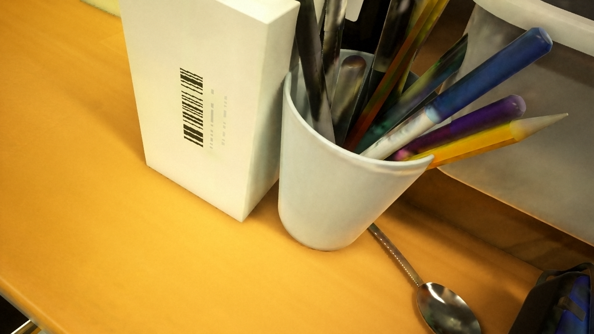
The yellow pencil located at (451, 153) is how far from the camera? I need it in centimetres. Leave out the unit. 13.7
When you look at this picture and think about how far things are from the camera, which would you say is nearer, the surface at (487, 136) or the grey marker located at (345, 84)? surface at (487, 136)
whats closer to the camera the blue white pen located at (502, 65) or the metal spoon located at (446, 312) blue white pen
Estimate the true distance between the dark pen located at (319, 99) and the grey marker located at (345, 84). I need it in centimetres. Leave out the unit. 1.4
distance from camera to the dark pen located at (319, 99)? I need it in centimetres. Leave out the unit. 16.2
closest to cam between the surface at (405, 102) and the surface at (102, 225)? surface at (405, 102)
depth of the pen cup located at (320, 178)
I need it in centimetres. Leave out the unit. 15.4
